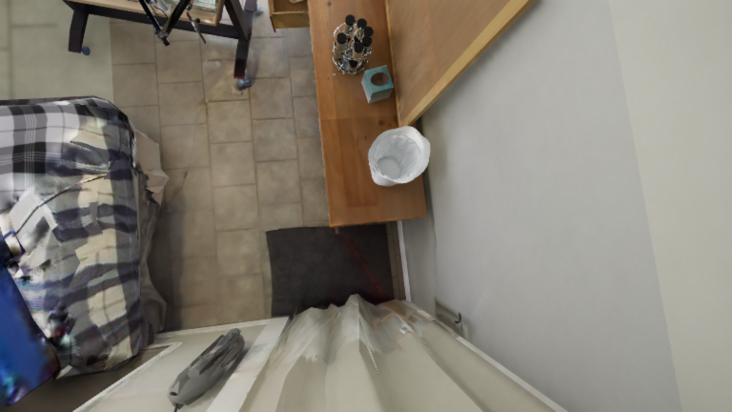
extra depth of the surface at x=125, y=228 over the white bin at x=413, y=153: 0.4 metres
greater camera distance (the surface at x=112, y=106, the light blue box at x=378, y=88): The surface at x=112, y=106
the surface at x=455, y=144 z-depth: 1.4 metres
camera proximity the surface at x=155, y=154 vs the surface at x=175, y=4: The surface at x=175, y=4
